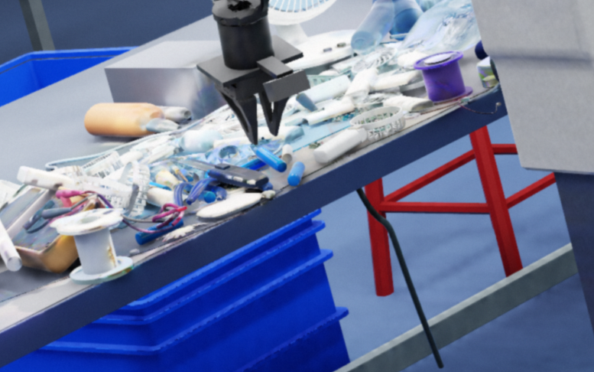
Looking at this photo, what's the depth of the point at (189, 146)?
Depth: 3.66 m.
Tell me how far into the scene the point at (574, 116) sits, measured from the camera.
Roughly 2.99 m from the viewpoint.
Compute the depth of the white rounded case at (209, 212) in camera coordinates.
Approximately 3.38 m.
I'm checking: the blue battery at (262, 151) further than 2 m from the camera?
yes
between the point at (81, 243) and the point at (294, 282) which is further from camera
The point at (294, 282) is the more distant one.
